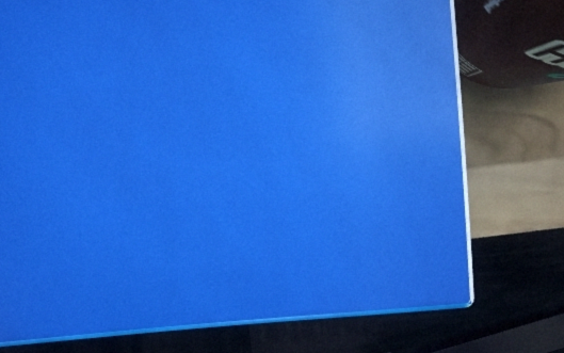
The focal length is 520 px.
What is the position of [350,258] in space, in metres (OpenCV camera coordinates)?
(0.011, 0.013, 0.081)

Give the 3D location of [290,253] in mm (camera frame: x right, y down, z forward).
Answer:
(1, 12, 81)

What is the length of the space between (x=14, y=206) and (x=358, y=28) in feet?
0.199

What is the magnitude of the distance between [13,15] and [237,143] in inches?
1.58

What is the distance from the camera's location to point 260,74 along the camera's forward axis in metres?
0.081

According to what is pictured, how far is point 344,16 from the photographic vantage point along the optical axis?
8.2cm

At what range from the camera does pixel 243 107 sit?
0.081 m

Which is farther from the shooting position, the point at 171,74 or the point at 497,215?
the point at 497,215

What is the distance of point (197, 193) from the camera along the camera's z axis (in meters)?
0.081

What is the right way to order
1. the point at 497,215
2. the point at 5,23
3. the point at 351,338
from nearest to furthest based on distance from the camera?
1. the point at 5,23
2. the point at 497,215
3. the point at 351,338

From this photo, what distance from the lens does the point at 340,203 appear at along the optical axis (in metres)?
0.081

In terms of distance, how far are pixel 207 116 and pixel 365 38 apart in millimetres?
27

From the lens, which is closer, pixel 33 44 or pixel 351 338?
pixel 33 44

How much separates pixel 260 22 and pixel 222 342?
3.370 feet

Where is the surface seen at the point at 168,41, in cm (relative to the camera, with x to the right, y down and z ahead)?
(-1.8, -2.1, 8.1)

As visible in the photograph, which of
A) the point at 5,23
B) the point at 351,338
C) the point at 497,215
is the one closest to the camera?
the point at 5,23

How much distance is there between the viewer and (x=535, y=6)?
0.353 ft

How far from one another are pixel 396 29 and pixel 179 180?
0.135 feet

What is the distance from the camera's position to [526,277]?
1059 millimetres

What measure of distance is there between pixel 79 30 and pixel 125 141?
19 mm

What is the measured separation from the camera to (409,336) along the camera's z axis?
3.438 feet

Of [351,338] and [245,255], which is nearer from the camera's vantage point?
[245,255]

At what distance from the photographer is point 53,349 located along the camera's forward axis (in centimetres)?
102.3
